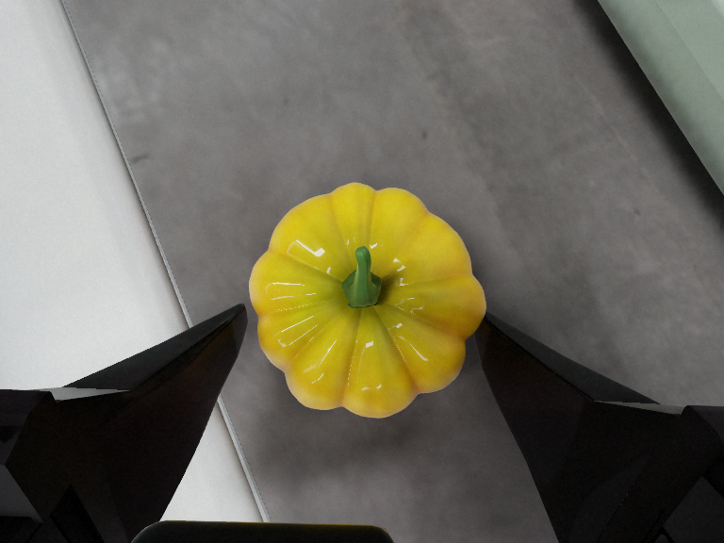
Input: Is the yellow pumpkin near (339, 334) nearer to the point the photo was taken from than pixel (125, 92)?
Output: Yes
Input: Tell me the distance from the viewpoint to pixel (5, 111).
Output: 15.6 centimetres
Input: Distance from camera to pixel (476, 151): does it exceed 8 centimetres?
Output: Yes
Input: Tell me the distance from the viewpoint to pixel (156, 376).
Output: 8.0 centimetres
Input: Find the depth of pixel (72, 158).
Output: 15.4 centimetres
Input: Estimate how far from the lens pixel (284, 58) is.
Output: 16.8 centimetres
